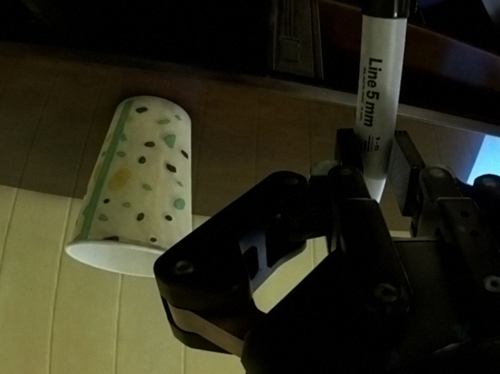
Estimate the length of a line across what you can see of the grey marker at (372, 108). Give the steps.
Actual size ≈ 1.6 cm
Endpoints: (356, 107), (396, 110)
Size in the image = sqrt((396 - 356)^2 + (110 - 107)^2) = 40 px
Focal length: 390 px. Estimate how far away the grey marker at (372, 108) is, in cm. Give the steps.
Depth = focal length * actual size / size in the image = 390 * 1.6 / 40 = 15.6 cm
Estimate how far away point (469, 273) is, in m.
0.080
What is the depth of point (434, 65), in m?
0.418
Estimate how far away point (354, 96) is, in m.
0.277
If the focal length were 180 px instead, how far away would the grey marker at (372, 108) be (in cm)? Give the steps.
Depth = focal length * actual size / size in the image = 180 * 1.6 / 40 = 7.2 cm
